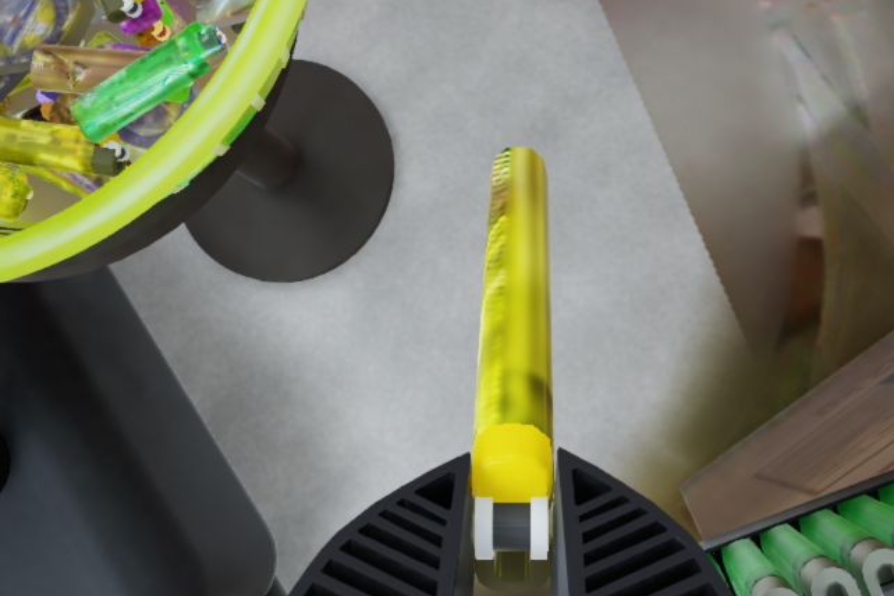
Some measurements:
> Width of the green lighter near (146, 89) please. No need to be exact. Tell me briefly.
Close to 2 cm.
> To grasp the yellow lighter near (510, 540), what opening width is needed? No need to be exact. Tell me briefly.
Around 1 cm across.
> What's the depth of the yellow-green plastic basket near (281, 6) in this frame? No need to be exact. Tell me briefly.
It's 34 cm away.
> how long is the thing, the green lighter near (146, 89)
No need to be exact. Tell me briefly.
Around 8 cm, longest side.
